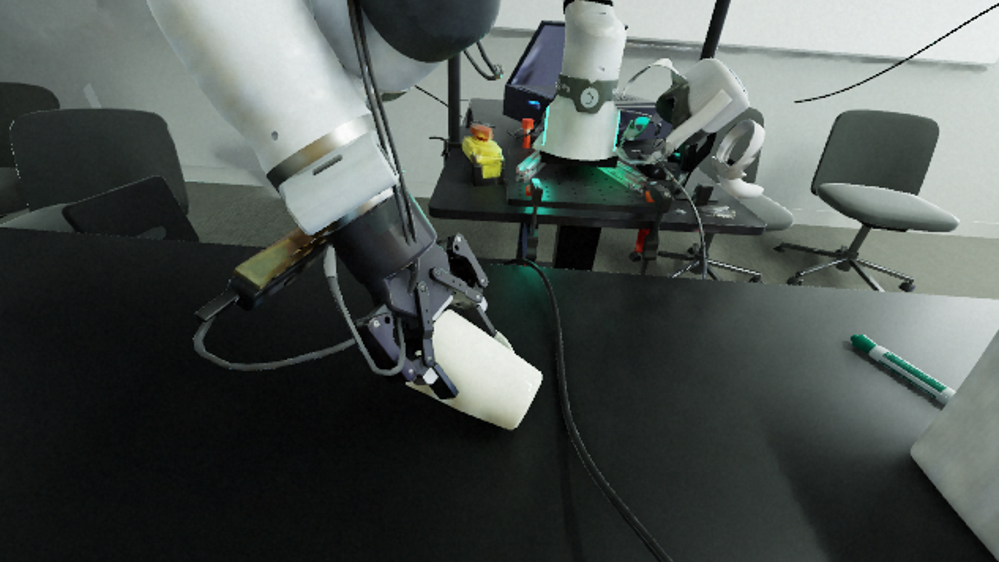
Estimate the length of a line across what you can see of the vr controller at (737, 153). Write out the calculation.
Actual size ≈ 13.7 cm
Edge pixels: (737, 123), (737, 197)
Size in pixels = 197 - 123 = 74 px
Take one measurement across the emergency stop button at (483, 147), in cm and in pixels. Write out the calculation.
Actual size ≈ 11.7 cm
Edge pixels: (483, 125), (483, 185)
Size in pixels = 185 - 125 = 60 px
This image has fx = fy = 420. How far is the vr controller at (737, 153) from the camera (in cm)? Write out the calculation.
Distance from the camera = focal length · actual size / size in pixels = 420 · 13.7 / 74 = 77.8 cm
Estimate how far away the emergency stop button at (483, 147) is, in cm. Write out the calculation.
Distance from the camera = focal length · actual size / size in pixels = 420 · 11.7 / 60 = 81.9 cm
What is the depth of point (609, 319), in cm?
57.9
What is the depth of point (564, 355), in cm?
51.1
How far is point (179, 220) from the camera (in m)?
1.449
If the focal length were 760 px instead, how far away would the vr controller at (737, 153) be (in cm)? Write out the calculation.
Distance from the camera = focal length · actual size / size in pixels = 760 · 13.7 / 74 = 140.7 cm
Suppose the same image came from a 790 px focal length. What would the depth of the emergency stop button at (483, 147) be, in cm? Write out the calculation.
Distance from the camera = focal length · actual size / size in pixels = 790 · 11.7 / 60 = 154.1 cm
